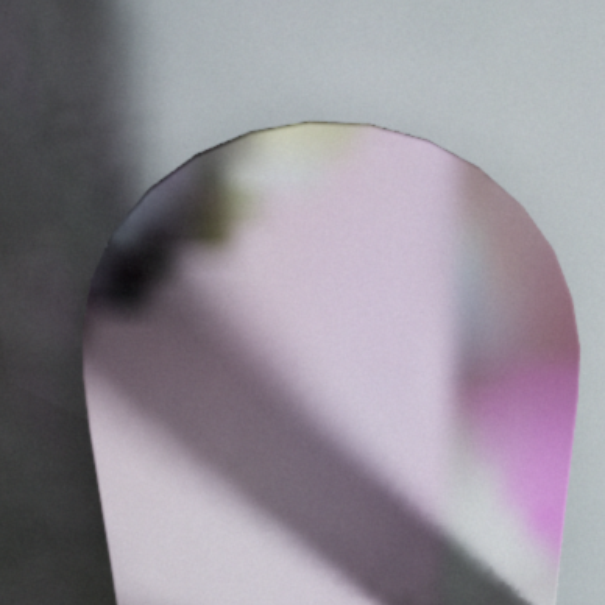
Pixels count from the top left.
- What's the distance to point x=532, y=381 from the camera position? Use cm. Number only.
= 7.4
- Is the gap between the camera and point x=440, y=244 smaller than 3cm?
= No
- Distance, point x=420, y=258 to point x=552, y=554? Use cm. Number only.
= 3.6
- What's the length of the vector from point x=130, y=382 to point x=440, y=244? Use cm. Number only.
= 3.2
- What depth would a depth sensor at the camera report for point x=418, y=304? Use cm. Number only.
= 7.2
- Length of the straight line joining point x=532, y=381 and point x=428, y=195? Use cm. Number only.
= 2.1
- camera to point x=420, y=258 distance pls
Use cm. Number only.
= 7.1
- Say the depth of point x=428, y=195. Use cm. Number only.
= 6.9
